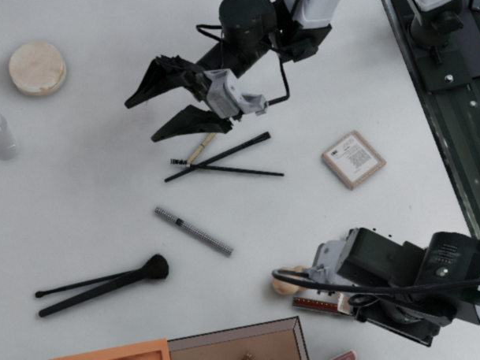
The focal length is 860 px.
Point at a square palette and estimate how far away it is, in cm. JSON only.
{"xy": [357, 154], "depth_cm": 128.2}
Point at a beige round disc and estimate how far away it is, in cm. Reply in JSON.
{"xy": [44, 68], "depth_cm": 136.3}
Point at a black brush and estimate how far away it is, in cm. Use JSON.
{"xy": [224, 154], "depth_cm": 130.2}
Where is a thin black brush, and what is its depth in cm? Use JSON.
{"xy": [39, 293], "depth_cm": 122.5}
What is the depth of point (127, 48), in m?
1.407
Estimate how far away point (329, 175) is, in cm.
128.5
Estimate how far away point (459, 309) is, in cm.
83.8
